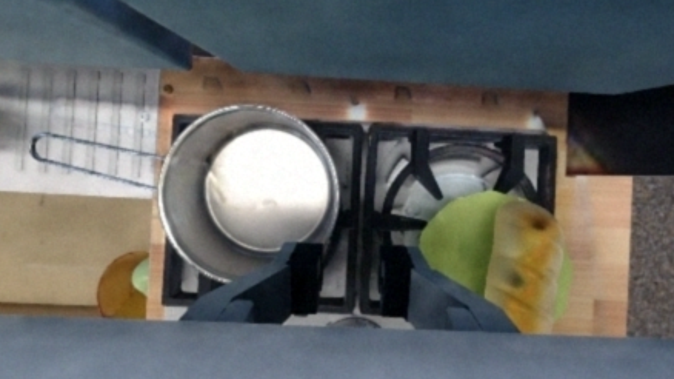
Q1. hmm, the silver pot located at 225,171... left of my hand or right?
[A] left [B] right
A1. [A]

Q2. Is the spot at 379,202 left or right of the gripper, and by how much?
A2. Right: 20 mm.

Q3. How far must the arm move sideways so the gripper is aligned with the spot at 19,74?
[A] left: 264 mm [B] right: 264 mm
A3. [A]

